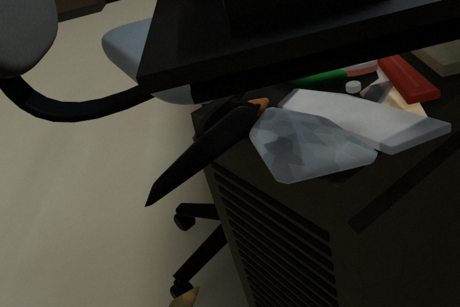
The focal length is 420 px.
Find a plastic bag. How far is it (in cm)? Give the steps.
Position in the image: (302, 135)
Edge pixels: (250, 140), (372, 162)
Span in pixels = sqrt((372 - 250)^2 + (162 - 140)^2) = 124 px
True span ≈ 9.9 cm
Depth = focal length * true span / span in pixels = 420 * 9.9 / 124 = 33.5 cm
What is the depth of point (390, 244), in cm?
33.8
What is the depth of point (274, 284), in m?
0.49
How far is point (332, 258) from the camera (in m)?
0.35
